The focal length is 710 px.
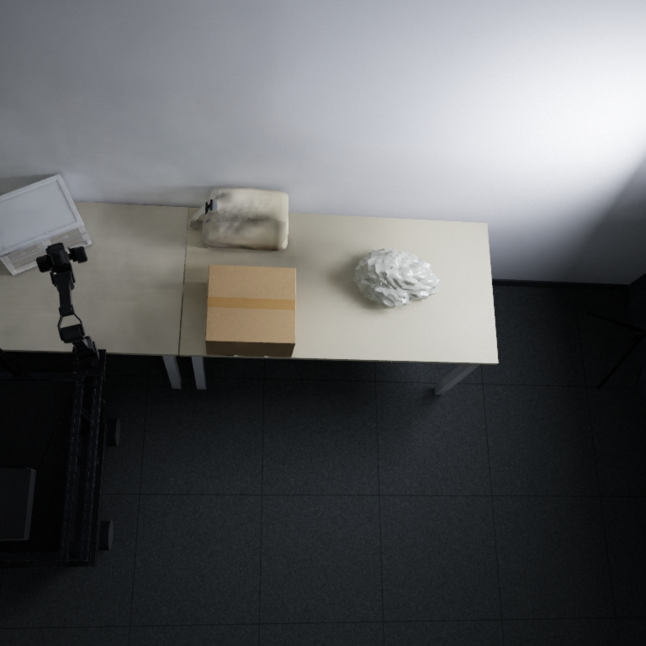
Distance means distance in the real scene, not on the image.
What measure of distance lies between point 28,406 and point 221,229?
3.474ft

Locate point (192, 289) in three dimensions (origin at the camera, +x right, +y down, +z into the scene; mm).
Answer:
(-568, -144, 3101)

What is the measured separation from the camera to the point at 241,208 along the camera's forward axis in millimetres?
2972

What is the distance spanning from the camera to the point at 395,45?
2.229m

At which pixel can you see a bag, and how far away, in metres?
[258, 225], 3.000 metres

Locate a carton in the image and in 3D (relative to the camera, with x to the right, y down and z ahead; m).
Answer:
[256,321], at (-0.270, -0.005, 2.880)

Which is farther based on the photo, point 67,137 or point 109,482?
point 109,482

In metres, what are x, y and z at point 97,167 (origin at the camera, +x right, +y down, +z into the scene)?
(-0.914, -0.631, 2.903)

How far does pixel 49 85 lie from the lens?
2.404m

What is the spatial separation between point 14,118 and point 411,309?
1.769 m

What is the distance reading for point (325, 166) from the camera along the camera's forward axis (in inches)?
114.30

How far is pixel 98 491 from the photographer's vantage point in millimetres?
3261

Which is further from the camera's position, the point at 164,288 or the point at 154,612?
the point at 154,612

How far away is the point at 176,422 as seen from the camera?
3652mm

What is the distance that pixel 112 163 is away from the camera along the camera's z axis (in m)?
2.873

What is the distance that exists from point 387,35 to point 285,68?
0.353 metres

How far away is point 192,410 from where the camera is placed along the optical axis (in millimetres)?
3682

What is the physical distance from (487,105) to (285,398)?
6.136 feet

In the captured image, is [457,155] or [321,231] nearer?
[457,155]
